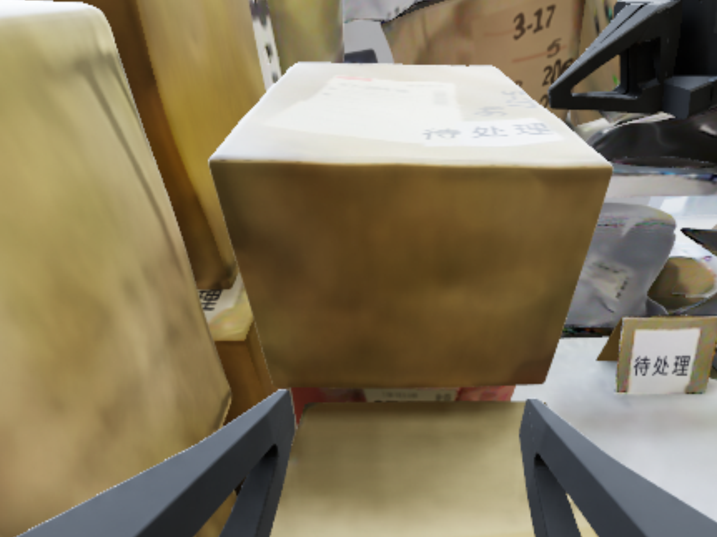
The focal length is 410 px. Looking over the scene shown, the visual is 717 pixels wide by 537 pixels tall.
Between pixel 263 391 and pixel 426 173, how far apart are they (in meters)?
0.155

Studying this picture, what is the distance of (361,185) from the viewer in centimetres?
14.6

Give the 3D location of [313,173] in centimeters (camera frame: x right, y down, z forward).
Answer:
(-1.3, -2.9, 14.5)

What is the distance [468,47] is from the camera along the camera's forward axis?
1.714ft

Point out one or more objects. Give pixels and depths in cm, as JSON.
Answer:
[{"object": "brown cardboard parcel", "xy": [363, 233], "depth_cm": 15.6}, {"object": "pending label card", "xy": [649, 346], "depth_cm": 41.5}]

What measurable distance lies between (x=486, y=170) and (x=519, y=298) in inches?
2.33

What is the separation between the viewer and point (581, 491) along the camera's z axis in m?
0.066

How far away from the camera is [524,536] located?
14.6 cm

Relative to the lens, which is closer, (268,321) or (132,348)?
(132,348)

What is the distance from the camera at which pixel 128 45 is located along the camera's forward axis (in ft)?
0.577

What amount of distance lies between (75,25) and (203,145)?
0.087m

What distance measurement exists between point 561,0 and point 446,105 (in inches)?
13.86

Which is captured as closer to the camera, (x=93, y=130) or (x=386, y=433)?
(x=93, y=130)

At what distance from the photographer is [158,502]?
61mm

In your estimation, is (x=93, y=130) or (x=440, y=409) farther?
(x=440, y=409)

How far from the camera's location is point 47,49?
0.393 feet

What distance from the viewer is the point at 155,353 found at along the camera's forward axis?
14.7cm

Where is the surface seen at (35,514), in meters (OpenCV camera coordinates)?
(-0.071, 0.056, 0.094)
